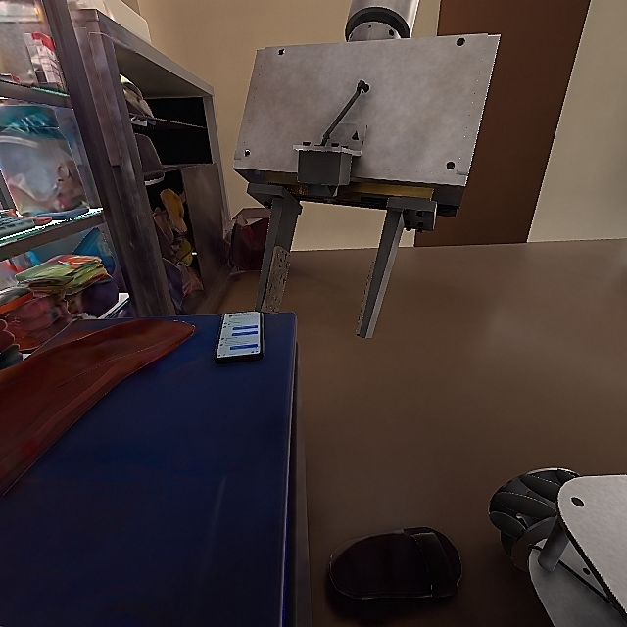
> Given the olive snack bag at (46, 281) and the slipper at (380, 573), return the one farther from the camera.
olive snack bag
> Quick one: the smartphone at (235, 329) nearer the lens than pixel (110, 390)? (Y/N)
N
> How much extra depth does the grey calculator at (23, 225) have over the red-orange cloth at (71, 384), in cm? A rough figure will do. Digits only.
20
